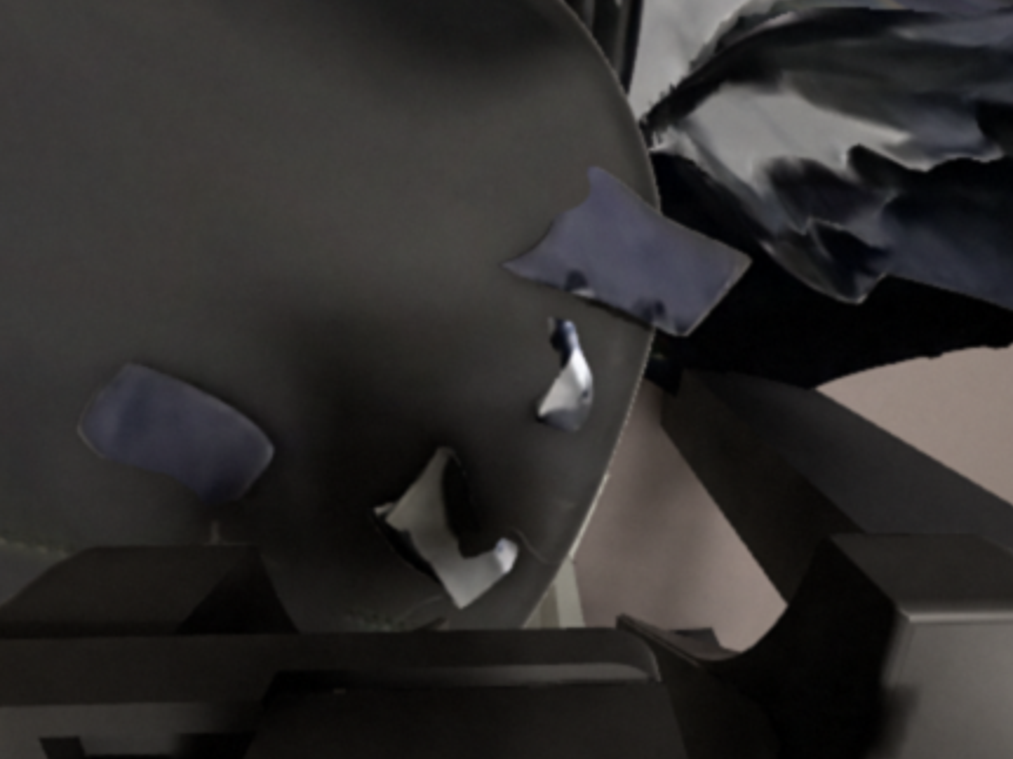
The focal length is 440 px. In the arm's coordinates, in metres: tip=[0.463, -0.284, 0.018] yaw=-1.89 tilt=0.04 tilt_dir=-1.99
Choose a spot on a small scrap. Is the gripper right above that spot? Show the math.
Small scrap: at (567, 412)
Spot straight below the gripper: (523, 472)
Gap right in the picture ≈ 0.021 m
Gap up in the picture ≈ 0.036 m
Picture right, in the arm's axes = (cos(yaw), sin(yaw)) = (cos(-1.89), sin(-1.89)) = (-0.314, -0.949)
Picture up, in the arm's axes = (-sin(yaw), cos(yaw)) = (0.949, -0.314)
Move = gap right · picture right + gap up · picture up = 0.021 · (-0.314, -0.949) + 0.036 · (0.949, -0.314) = (0.028, -0.031) m
New position = tip + move = (0.463, -0.284) + (0.028, -0.031) = (0.491, -0.315) m
Distance to move = √(0.028² + (-0.031)²) = 0.042 m
Lined up (within 0.02 m)? 0.042 ≥ 0.02, so no
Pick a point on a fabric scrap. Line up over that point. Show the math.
Fabric scrap: at (417, 539)
Spot straight below the gripper: (523, 472)
Gap right in the picture ≈ -0.052 m
Gap up in the picture ≈ -0.027 m
Picture right, in the arm's axes = (cos(yaw), sin(yaw)) = (cos(-1.89), sin(-1.89)) = (-0.314, -0.949)
Picture up, in the arm's axes = (-sin(yaw), cos(yaw)) = (0.949, -0.314)
Move = gap right · picture right + gap up · picture up = -0.052 · (-0.314, -0.949) + (-0.027) · (0.949, -0.314) = (-0.009, 0.058) m
New position = tip + move = (0.463, -0.284) + (-0.009, 0.058) = (0.454, -0.226) m
Distance to move = √((-0.009)² + 0.058²) = 0.059 m
Already lined up (within 0.02 m)? 0.059 ≥ 0.02, so no
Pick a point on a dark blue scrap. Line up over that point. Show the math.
Dark blue scrap: at (628, 254)
Spot straight below the gripper: (523, 472)
Gap right in the picture ≈ 0.046 m
Gap up in the picture ≈ 0.109 m
Picture right, in the arm's axes = (cos(yaw), sin(yaw)) = (cos(-1.89), sin(-1.89)) = (-0.314, -0.949)
Picture up, in the arm's axes = (-sin(yaw), cos(yaw)) = (0.949, -0.314)
Move = gap right · picture right + gap up · picture up = 0.046 · (-0.314, -0.949) + 0.109 · (0.949, -0.314) = (0.089, -0.078) m
New position = tip + move = (0.463, -0.284) + (0.089, -0.078) = (0.552, -0.362) m
Distance to move = √(0.089² + (-0.078)²) = 0.118 m
Already lined up (within 0.02 m)? 0.118 ≥ 0.02, so no
